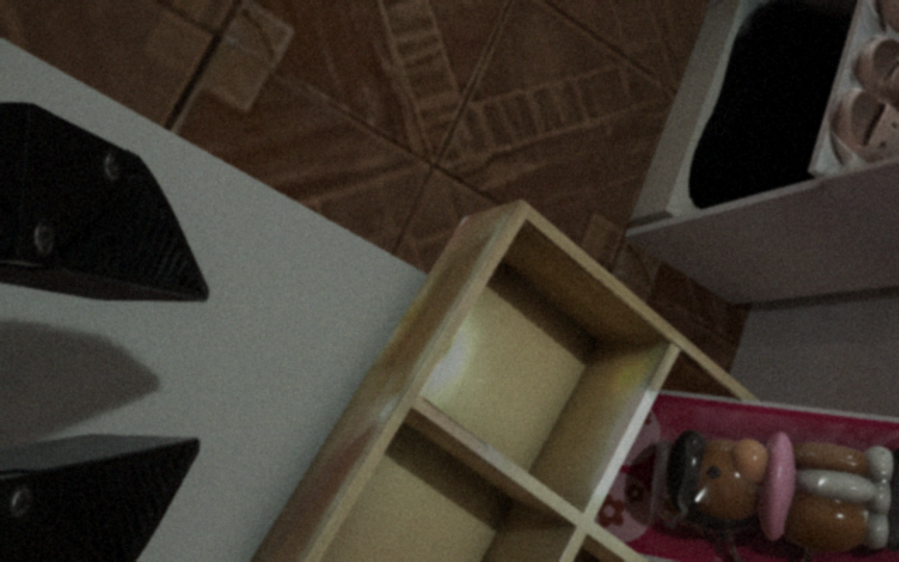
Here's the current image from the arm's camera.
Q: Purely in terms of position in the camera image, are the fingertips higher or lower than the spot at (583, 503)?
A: higher
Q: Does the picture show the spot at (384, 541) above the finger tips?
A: no
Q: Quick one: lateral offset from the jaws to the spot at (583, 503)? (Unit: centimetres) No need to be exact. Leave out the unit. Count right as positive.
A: +10
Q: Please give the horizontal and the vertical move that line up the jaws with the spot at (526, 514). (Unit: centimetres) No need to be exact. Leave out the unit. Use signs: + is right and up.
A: [+9, -5]
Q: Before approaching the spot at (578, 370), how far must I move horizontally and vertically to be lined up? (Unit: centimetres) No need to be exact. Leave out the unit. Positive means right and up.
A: [+11, +0]
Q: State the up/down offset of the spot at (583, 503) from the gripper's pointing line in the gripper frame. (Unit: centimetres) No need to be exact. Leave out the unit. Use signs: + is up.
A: -4
